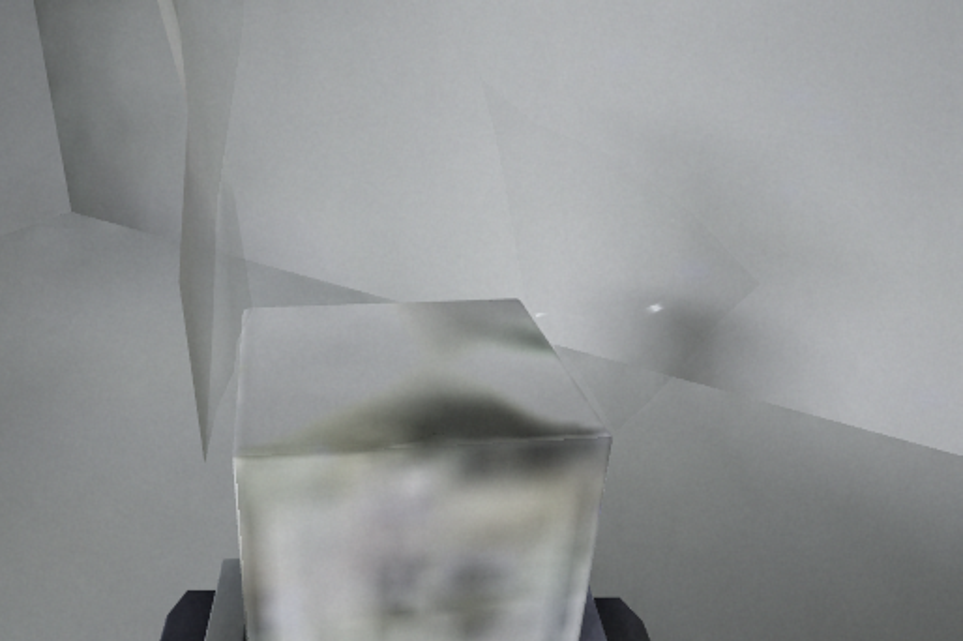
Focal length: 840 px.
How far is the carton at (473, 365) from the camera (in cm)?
8.5
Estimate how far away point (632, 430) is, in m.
0.301
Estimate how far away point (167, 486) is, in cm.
27.2
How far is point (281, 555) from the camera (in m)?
0.090
